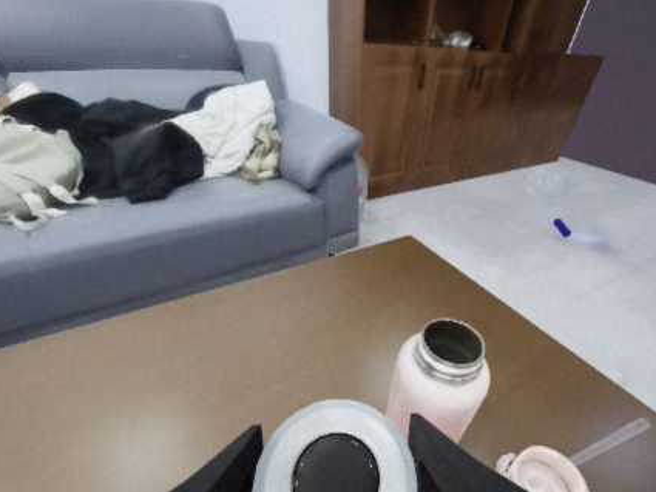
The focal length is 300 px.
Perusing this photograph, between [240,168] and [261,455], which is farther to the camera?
[240,168]

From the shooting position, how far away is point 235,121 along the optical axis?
49.63 inches

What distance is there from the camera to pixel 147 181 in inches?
41.24

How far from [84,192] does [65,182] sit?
46mm

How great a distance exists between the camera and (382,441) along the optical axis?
0.091m

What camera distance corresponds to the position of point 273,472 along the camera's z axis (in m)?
0.087

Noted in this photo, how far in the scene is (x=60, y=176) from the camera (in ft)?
3.355

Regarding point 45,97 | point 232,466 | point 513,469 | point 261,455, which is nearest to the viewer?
point 232,466

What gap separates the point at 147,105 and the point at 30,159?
1.312 feet

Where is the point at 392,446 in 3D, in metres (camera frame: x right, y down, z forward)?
(0.022, 0.068, 0.089)

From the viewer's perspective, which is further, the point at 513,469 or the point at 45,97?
the point at 45,97

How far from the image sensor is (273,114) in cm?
130.3

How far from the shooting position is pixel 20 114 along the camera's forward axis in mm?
1095

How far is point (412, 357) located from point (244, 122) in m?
1.195

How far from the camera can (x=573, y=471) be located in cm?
24.7

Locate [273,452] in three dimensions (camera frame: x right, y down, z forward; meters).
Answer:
(-0.017, 0.068, 0.091)

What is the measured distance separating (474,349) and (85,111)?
134.3 cm
